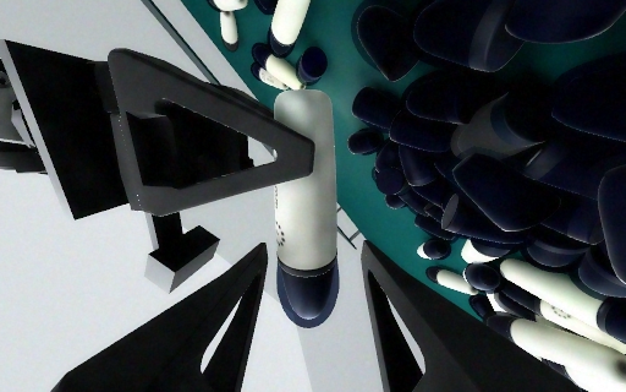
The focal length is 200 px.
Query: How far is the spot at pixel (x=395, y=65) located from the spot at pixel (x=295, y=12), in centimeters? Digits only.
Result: 15
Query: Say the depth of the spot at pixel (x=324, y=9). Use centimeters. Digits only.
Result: 22
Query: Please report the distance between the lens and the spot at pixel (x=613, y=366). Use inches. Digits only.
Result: 7
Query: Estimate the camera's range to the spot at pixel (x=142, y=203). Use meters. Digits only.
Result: 0.09
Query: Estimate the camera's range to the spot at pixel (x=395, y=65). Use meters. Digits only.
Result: 0.15
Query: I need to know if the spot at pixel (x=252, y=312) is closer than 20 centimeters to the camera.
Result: Yes.
